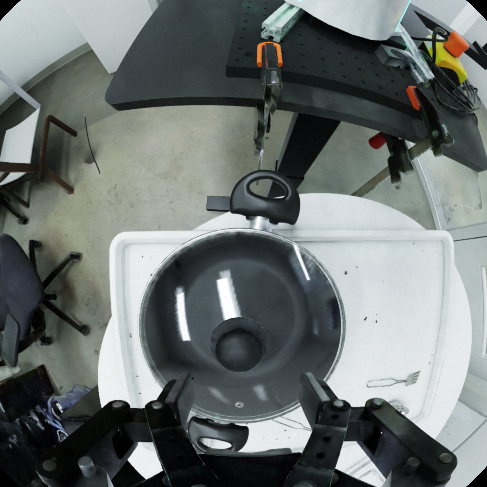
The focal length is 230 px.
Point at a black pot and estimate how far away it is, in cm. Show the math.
Position in the image: (241, 204)
Opposite edges: (231, 194), (300, 206)
Span in pixels = √((300 - 231)² + (206 - 194)²) = 70 px
Actual span ≈ 8.1 cm
Depth = focal length · actual span / span in pixels = 230 · 8.1 / 70 = 26.6 cm
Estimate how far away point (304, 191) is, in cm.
109.1
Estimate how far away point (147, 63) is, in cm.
21.8
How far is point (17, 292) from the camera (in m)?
0.661
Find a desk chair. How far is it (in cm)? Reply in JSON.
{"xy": [21, 280], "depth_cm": 66.6}
